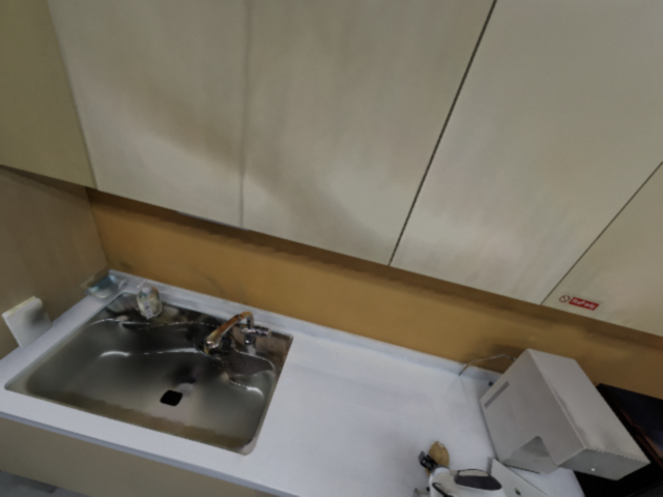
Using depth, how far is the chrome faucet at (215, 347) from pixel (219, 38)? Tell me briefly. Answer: Approximately 86.0 centimeters.
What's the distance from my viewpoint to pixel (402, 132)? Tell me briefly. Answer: The camera is 56.6 centimeters from pixel (402, 132).
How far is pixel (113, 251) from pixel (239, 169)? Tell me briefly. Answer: That's roughly 104.3 centimeters.
